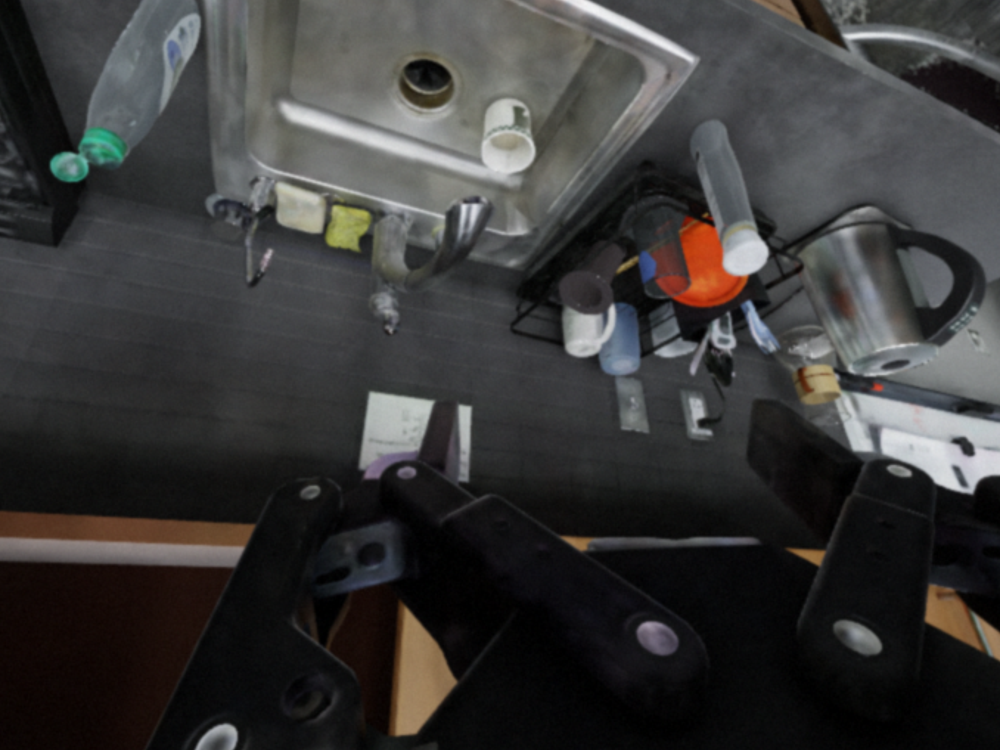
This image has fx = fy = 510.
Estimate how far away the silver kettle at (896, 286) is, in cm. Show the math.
Real size ≈ 23.9 cm
Opposite edges: (868, 220), (928, 361)
Size in the image = √((928 − 868)² + (361 − 220)²) = 153 px
Depth = focal length × real size / size in the image = 510 × 23.9 / 153 = 79.7 cm
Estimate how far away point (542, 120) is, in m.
0.839
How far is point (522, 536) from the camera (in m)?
0.080
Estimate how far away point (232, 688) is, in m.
0.061
